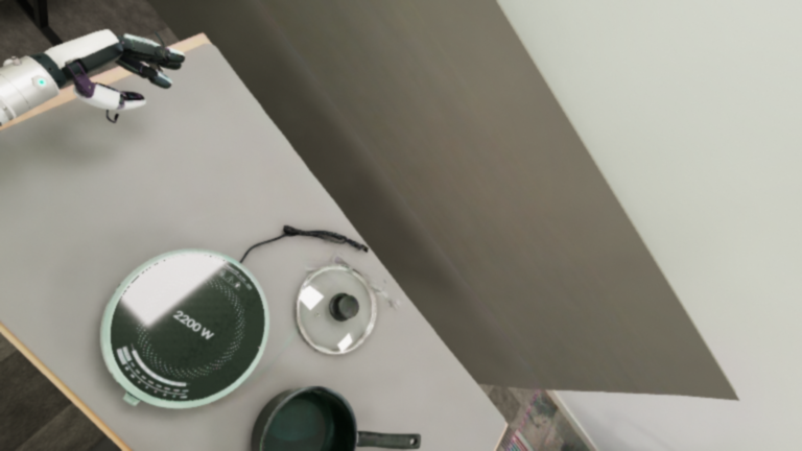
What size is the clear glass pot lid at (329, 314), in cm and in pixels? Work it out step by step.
Physical span ≈ 19.4 cm
Endpoints: (305, 339), (366, 278)
Apparent span = √((366 − 305)² + (339 − 278)²) = 86 px
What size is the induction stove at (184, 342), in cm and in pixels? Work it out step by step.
Physical span ≈ 25.8 cm
Endpoints: (184, 249), (184, 408)
Apparent span = 408 − 249 = 159 px
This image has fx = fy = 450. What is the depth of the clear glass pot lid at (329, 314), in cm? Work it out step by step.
Distance from the camera = focal length × physical span ÷ apparent span = 450 × 19.4 ÷ 86 = 101.5 cm
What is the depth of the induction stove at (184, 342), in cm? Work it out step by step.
Distance from the camera = focal length × physical span ÷ apparent span = 450 × 25.8 ÷ 159 = 73.0 cm
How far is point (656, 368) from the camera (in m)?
1.284
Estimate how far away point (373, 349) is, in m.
1.035
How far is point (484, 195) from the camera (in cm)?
126.9
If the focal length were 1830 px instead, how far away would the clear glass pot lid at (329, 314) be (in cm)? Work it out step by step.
Distance from the camera = focal length × physical span ÷ apparent span = 1830 × 19.4 ÷ 86 = 412.8 cm
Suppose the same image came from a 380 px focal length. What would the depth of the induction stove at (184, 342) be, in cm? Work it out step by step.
Distance from the camera = focal length × physical span ÷ apparent span = 380 × 25.8 ÷ 159 = 61.7 cm
